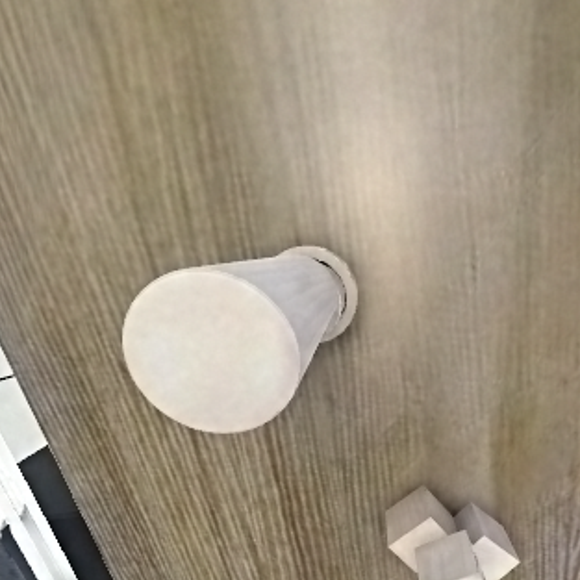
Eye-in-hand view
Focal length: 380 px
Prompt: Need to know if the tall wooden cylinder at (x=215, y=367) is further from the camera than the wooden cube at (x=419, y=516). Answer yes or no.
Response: No.

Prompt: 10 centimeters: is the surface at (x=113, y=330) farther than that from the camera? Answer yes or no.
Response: Yes.

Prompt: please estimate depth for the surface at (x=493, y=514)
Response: Roughly 17.9 centimeters.

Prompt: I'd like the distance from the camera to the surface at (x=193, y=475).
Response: Roughly 21.2 centimeters.

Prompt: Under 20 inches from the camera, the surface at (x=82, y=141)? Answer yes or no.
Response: Yes.

